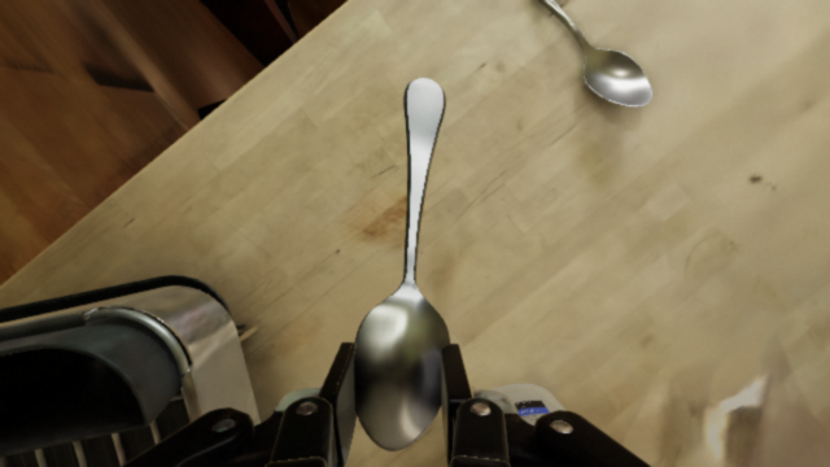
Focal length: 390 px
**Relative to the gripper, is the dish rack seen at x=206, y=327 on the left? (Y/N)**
Y.

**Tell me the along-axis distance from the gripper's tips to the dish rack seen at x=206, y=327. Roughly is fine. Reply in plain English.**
In the pointing direction, the distance still to close between the jaws and the dish rack seen at x=206, y=327 is 4 in.

